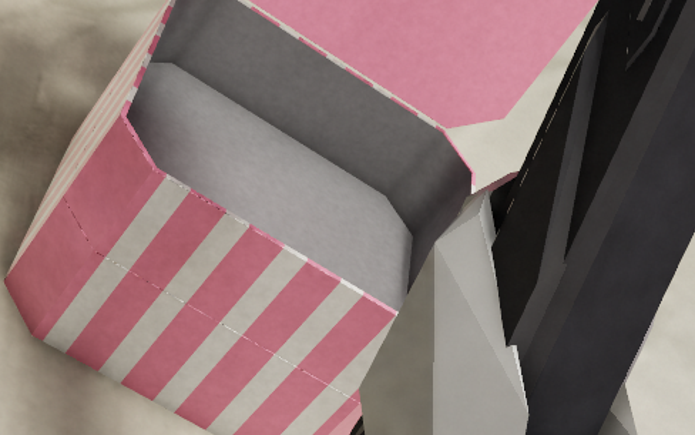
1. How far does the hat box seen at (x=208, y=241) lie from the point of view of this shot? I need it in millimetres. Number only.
698
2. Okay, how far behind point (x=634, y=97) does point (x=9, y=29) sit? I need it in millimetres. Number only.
476
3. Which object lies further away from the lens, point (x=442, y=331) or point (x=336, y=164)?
point (x=336, y=164)
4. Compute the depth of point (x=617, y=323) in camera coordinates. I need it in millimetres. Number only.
461
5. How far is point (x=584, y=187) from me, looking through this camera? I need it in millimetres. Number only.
449
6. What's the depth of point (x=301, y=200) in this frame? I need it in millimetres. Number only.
851
